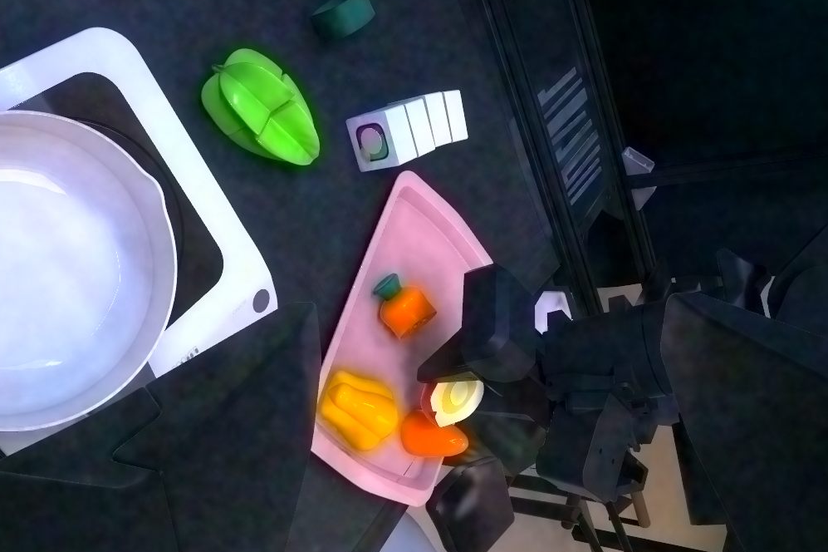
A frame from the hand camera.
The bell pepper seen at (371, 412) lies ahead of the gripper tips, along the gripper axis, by 0.29 meters.
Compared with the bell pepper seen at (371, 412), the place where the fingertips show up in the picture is higher.
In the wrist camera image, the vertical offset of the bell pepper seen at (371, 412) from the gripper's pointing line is 0.21 meters down.
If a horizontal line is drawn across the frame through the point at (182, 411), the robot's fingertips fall above it.
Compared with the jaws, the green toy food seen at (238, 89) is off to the left.
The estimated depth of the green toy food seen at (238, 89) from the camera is 0.36 meters.
